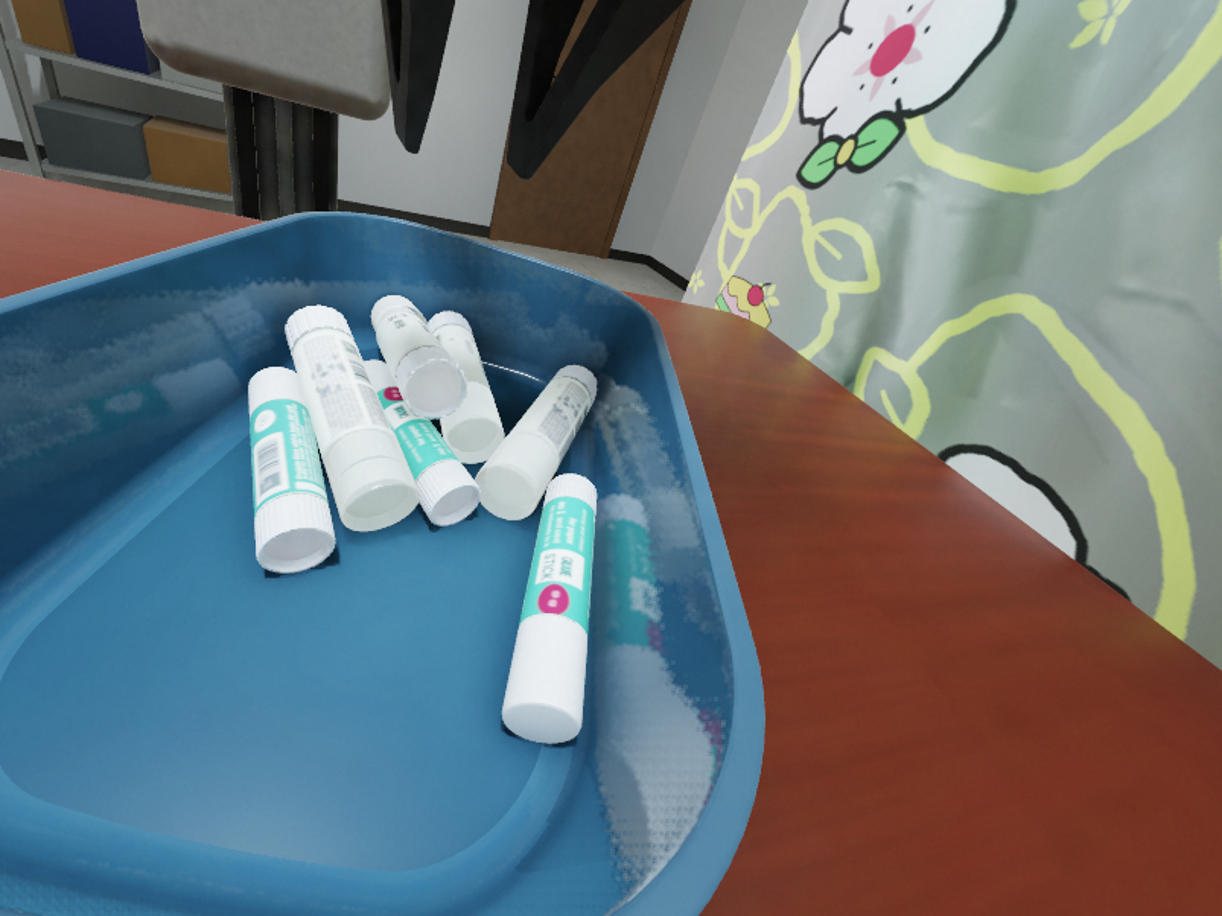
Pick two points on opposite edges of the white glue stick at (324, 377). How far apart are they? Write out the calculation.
True size: about 2.3 cm
Endpoints: (301, 387), (363, 361)
Size in the image = sqrt((363 - 301)^2 + (387 - 361)^2) = 67 px
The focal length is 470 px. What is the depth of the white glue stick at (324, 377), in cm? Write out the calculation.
Distance = focal length * true size / size in the image = 470 * 2.3 / 67 = 16.1 cm
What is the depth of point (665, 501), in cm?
12.3
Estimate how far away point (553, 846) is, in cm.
8.8
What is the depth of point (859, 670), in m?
0.16
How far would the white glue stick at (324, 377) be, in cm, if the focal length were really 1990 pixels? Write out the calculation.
Distance = focal length * true size / size in the image = 1990 * 2.3 / 67 = 68.3 cm
